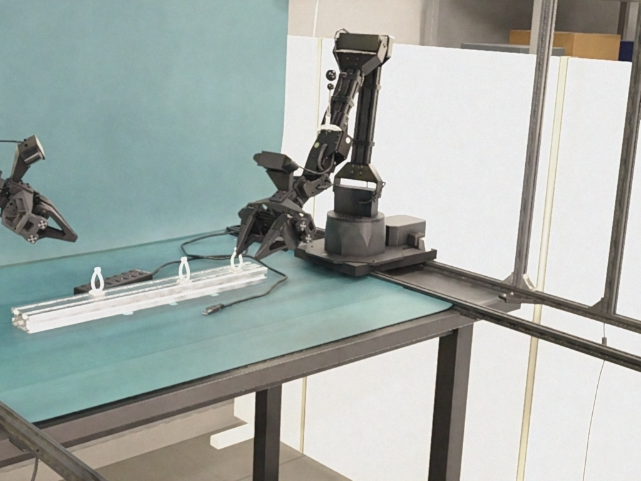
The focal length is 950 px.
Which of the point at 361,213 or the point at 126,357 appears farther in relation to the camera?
the point at 361,213

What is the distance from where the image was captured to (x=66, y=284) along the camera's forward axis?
177.8 cm

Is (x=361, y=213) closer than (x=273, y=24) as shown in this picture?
Yes

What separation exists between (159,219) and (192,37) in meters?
0.408

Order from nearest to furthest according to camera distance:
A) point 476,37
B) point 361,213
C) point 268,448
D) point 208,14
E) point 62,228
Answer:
1. point 62,228
2. point 361,213
3. point 208,14
4. point 268,448
5. point 476,37

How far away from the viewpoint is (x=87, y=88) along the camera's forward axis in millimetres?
1939

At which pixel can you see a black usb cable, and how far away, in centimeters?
(220,257), 197.3 centimeters

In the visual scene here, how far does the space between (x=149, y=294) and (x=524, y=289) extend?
0.716 metres

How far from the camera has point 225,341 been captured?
4.984ft

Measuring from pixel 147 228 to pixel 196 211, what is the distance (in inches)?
5.45

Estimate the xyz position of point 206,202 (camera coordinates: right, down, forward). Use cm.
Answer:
(-26.4, -8.8, 220.3)

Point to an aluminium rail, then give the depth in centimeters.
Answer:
(45, 310), 154.5 centimeters

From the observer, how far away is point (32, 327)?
1.509 m

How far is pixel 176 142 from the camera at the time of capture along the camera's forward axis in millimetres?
2114

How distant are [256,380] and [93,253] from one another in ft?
2.347

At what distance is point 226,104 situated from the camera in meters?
2.186

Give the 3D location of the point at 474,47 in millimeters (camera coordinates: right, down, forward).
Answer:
(497, -622, 3050)

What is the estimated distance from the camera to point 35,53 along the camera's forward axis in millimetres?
1849

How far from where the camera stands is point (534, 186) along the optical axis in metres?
1.806
